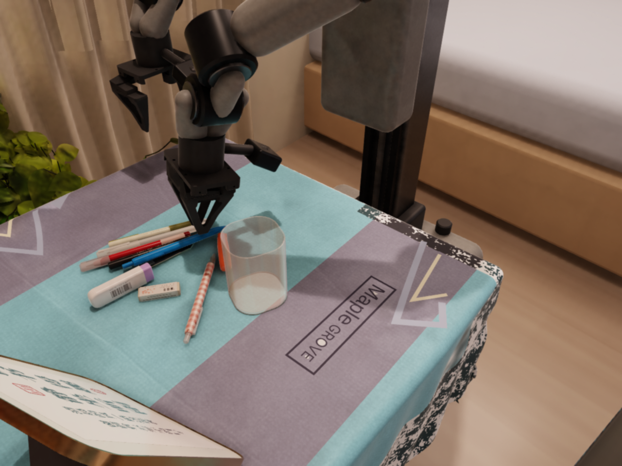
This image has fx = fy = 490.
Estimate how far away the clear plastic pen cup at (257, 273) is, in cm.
59.6
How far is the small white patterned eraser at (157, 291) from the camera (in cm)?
59.5
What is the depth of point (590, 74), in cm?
132.7
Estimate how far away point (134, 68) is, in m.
0.74
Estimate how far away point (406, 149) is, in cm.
105.8
